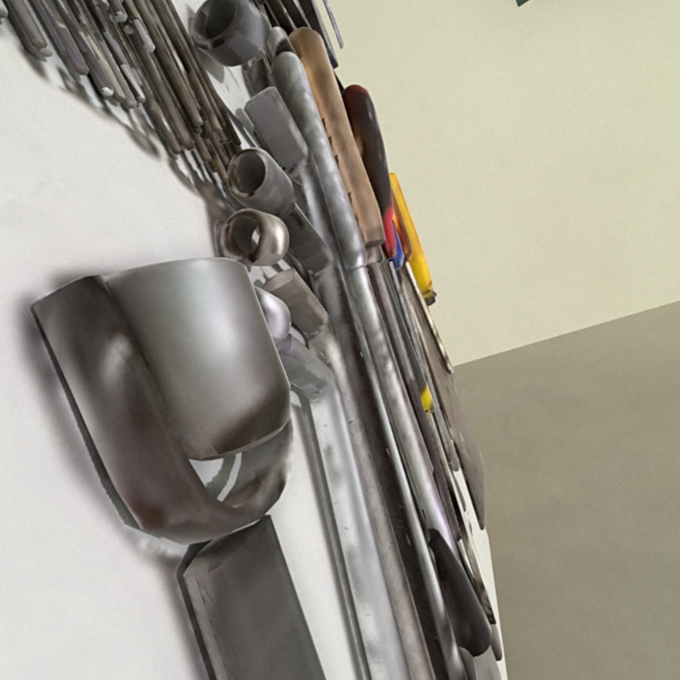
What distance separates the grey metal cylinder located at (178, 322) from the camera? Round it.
4 centimetres.
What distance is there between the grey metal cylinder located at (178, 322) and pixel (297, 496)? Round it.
5 centimetres.
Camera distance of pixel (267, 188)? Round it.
8 centimetres.
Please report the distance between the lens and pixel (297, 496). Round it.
7 centimetres.
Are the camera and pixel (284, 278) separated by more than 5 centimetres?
Yes.
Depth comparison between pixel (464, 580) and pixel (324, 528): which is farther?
Pixel (464, 580).
